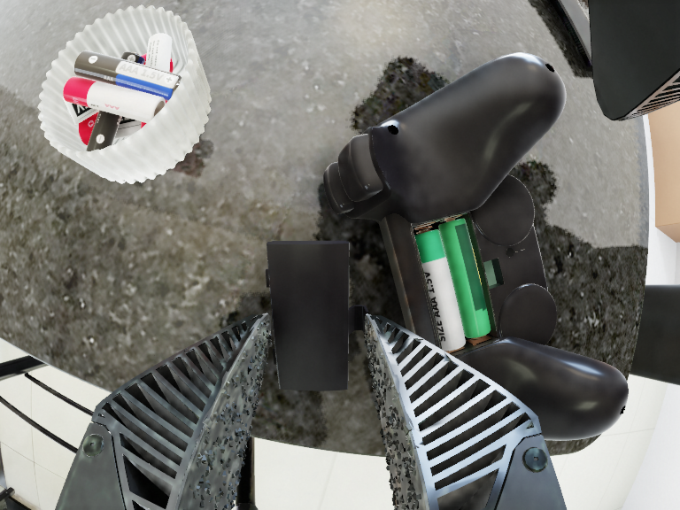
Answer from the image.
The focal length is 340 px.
Question: What's the distance between the gripper's fingertips and the black bar stool at pixel x=24, y=365? Give it in centimetres.
Answer: 40.2 centimeters

